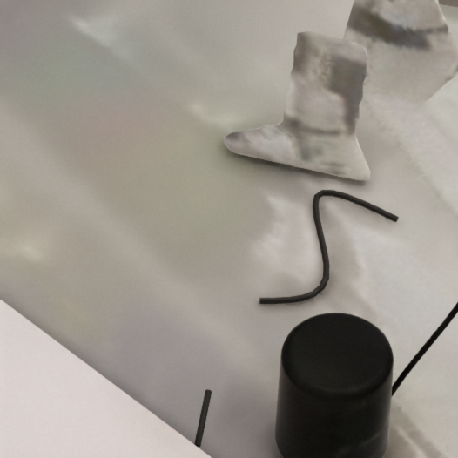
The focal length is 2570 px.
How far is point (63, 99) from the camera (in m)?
2.073
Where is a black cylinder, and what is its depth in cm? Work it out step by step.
Pixel: (315, 402)
Endpoints: (278, 383), (391, 389)
Span in the image = √((391 − 278)² + (389 − 383)²) = 113 px
Actual span ≈ 7.8 cm
Distance = focal length × actual span ÷ span in the image = 2570 × 7.8 ÷ 113 = 177.4 cm
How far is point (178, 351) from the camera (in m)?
1.899
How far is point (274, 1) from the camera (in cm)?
216.3
